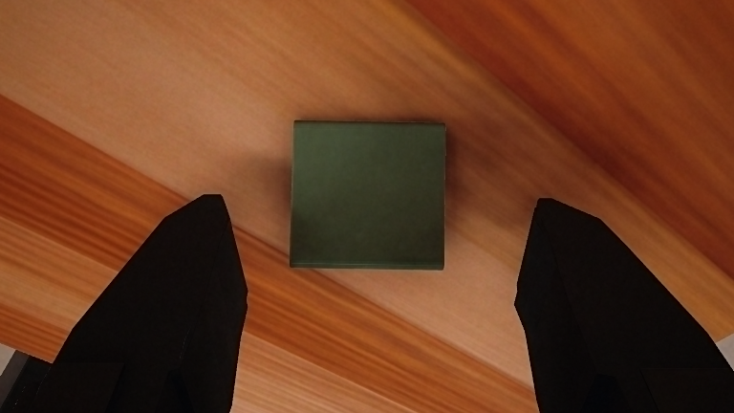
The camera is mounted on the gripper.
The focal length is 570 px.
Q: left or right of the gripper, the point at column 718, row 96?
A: Right, no doubt.
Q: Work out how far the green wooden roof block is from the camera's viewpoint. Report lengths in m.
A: The green wooden roof block sits about 0.108 metres away.
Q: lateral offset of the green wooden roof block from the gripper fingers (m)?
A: 0.003 metres to the left, approximately.
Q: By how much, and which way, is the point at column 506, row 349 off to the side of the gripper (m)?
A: 0.035 metres to the right, roughly.
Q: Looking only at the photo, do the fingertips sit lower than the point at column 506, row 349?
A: No.
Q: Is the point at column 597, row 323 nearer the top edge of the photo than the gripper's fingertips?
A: No.
